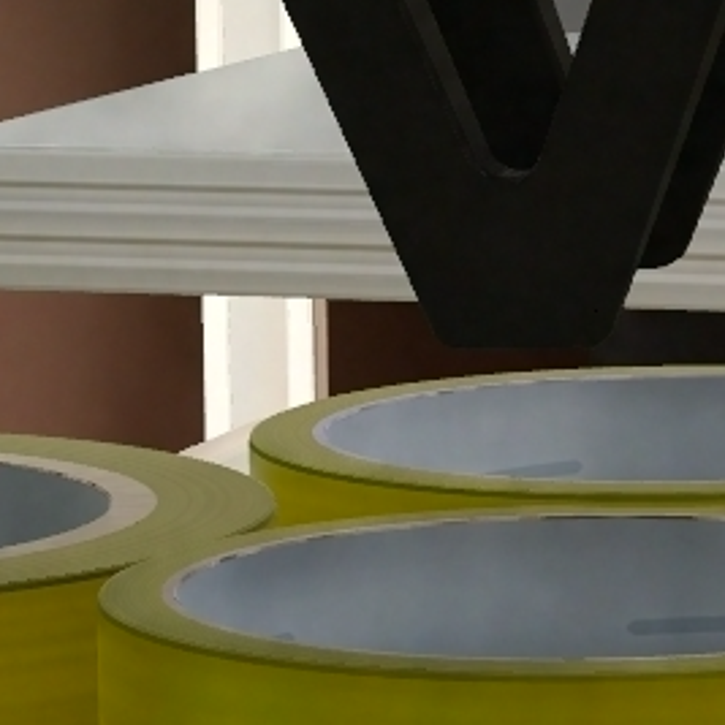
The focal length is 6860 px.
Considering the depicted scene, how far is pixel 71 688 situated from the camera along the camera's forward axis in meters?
0.647

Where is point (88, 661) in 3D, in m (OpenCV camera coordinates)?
(-0.026, 0.028, 0.648)

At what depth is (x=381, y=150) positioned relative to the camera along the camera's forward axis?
56.6cm

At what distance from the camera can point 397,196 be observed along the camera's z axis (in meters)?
0.567

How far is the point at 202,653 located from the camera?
23.77 inches

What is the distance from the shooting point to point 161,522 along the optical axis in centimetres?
67.5

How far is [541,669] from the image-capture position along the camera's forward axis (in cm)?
59.0

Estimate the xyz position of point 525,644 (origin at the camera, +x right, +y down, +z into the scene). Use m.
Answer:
(0.016, 0.028, 0.671)

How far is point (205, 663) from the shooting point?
604mm

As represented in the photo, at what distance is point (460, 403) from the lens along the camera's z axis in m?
0.748

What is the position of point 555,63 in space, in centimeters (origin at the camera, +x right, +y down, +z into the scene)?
(1.7, -2.7, 61.1)

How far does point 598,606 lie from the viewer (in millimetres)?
671
